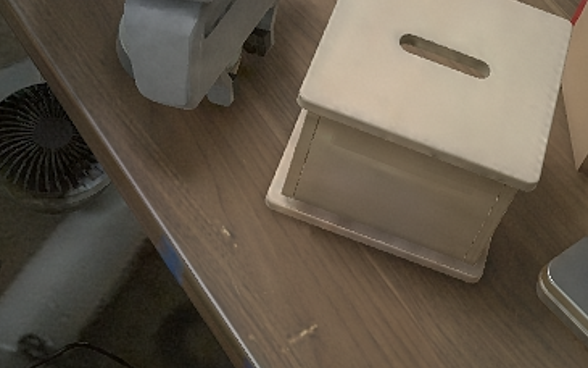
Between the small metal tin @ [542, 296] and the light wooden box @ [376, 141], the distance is 0.16 m.
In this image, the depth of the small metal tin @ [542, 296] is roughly 0.79 m.
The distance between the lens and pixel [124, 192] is 0.80 m.
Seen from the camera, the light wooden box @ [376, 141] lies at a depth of 0.73 m.
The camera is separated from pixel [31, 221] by 1.79 m.
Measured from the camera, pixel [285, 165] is 0.80 m away.
